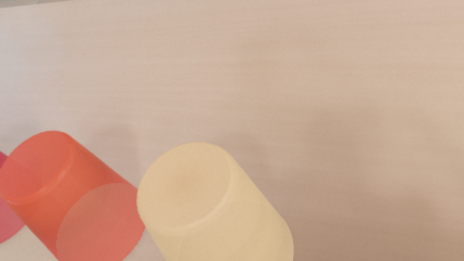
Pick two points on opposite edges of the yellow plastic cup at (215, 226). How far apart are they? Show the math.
Actual span ≈ 6.3 cm
Edges: (164, 257), (264, 197)
Apparent span = √((264 - 164)² + (257 - 197)²) = 117 px
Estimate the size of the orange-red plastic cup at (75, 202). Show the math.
Actual span ≈ 10.3 cm
Edges: (18, 145), (127, 254)
Apparent span = √((127 - 18)² + (254 - 145)²) = 154 px
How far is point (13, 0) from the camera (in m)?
0.696
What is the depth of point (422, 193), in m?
0.272
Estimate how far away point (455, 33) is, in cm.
33.6
